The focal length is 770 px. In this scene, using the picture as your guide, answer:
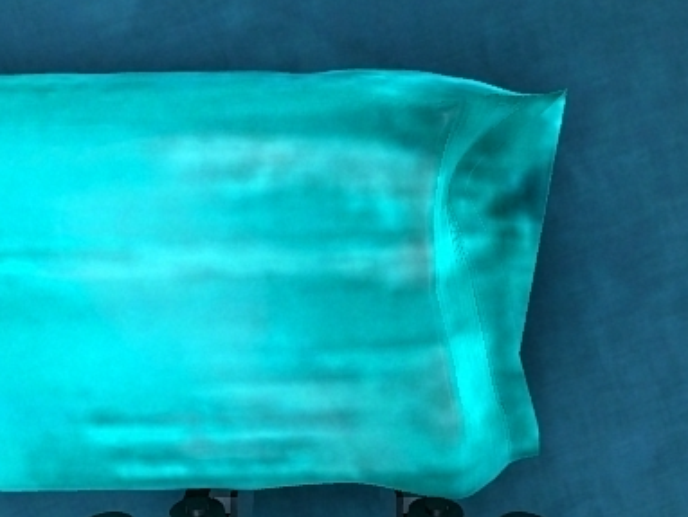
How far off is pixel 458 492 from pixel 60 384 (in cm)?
9.2

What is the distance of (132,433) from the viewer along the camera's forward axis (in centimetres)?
16.8

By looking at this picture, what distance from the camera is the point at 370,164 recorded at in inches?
6.31

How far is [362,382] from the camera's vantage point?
0.169 metres

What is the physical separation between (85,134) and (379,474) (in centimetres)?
9.8

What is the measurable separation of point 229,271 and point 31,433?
0.186 feet

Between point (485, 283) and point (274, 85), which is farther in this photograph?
point (485, 283)

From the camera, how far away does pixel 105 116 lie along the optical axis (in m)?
0.157

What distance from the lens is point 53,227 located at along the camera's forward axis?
157 millimetres

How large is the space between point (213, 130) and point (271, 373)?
53mm

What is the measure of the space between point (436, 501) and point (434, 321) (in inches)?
1.57

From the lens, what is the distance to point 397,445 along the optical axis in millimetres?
172

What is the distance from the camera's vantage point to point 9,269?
158mm

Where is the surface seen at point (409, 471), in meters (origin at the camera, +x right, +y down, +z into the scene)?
(0.014, 0.047, 0.174)

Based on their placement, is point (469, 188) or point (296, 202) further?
point (469, 188)

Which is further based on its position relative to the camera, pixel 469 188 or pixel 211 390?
pixel 469 188

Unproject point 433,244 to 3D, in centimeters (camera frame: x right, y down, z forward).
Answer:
(1.9, -0.3, 16.8)

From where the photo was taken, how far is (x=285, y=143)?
0.518 ft

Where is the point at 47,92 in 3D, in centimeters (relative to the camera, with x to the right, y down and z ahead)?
(-6.4, -3.6, 16.2)

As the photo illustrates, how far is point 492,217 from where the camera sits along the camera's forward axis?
0.189 metres

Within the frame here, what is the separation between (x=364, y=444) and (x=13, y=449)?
77 mm
